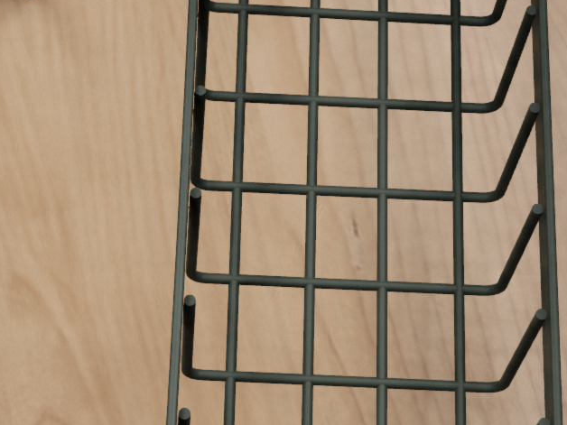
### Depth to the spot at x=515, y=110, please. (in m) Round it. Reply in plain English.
It's about 0.72 meters away.

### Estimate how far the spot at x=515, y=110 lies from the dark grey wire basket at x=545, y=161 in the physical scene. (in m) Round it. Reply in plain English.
It comes to 0.23 meters.

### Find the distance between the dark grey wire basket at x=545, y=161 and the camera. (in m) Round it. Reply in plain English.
Close to 0.49 meters.

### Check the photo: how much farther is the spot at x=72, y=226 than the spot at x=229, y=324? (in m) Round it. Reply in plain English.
The spot at x=72, y=226 sits 0.16 meters further back.

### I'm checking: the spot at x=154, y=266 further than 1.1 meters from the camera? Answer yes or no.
No.

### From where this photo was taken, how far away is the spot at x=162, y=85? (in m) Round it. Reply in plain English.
Approximately 0.72 meters.

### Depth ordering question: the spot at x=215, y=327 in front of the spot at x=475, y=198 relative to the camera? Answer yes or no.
No.

